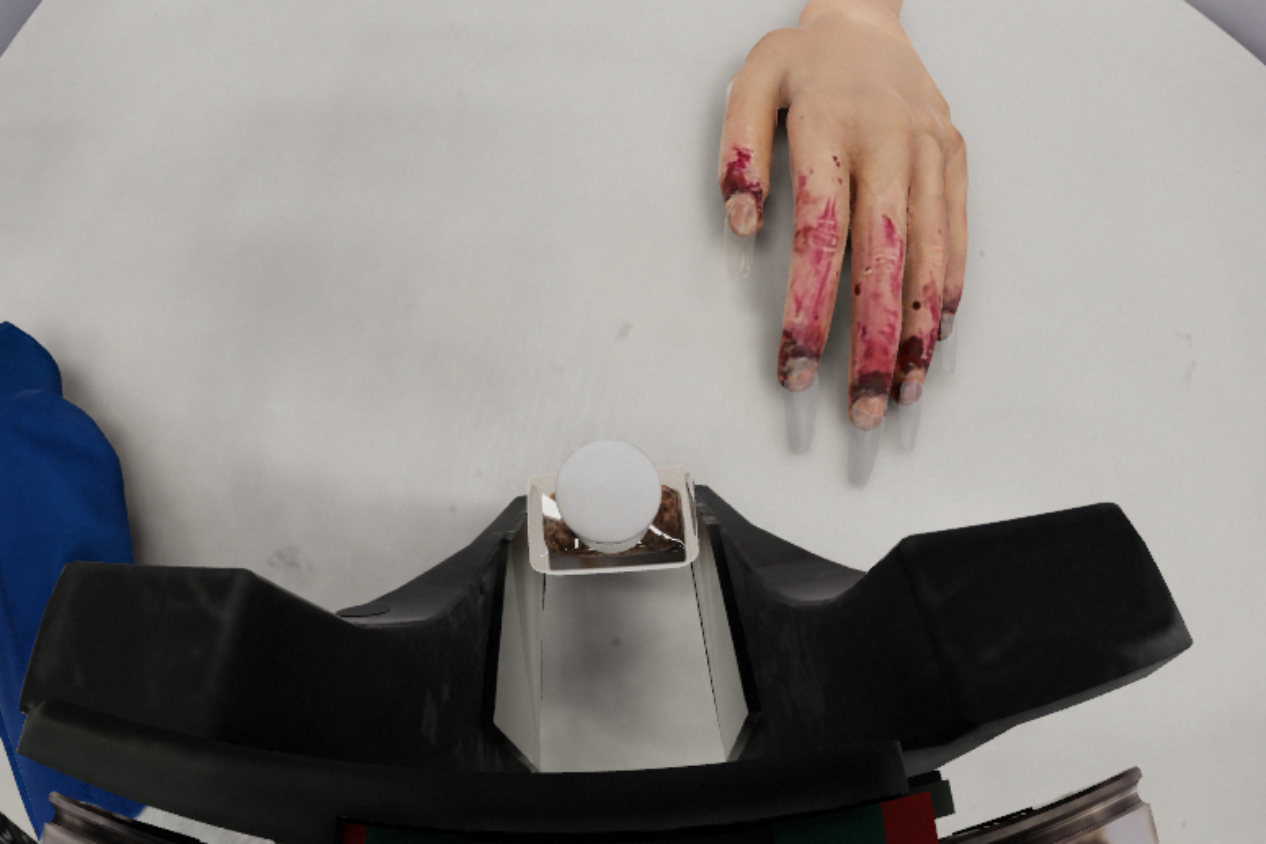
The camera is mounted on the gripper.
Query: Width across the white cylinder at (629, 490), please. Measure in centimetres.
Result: 1.6 centimetres
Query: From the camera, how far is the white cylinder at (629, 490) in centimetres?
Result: 8.9 centimetres
